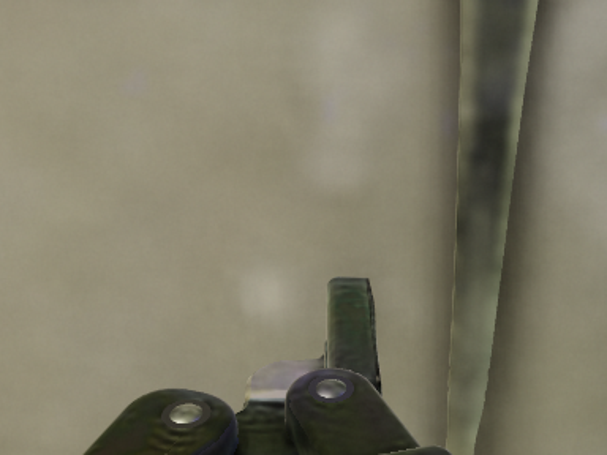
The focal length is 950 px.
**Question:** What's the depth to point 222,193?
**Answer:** The depth of point 222,193 is 19.4 cm.

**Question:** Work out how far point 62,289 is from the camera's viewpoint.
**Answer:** The estimated depth of point 62,289 from the camera is 20.2 cm.

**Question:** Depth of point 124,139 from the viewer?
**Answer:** Looking through the camera, point 124,139 is about 19.1 cm away.

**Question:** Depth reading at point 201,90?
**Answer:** The distance from the camera to point 201,90 comes out to 18.7 cm.

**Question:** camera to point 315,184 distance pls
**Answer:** From the lens, point 315,184 is about 19.3 cm away.

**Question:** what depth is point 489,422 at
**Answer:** Looking through the camera, point 489,422 is about 21.1 cm away.

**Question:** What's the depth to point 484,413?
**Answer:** From the lens, point 484,413 is about 21.1 cm away.

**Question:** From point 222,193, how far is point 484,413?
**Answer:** From point 222,193 to point 484,413 it is 7.6 cm.

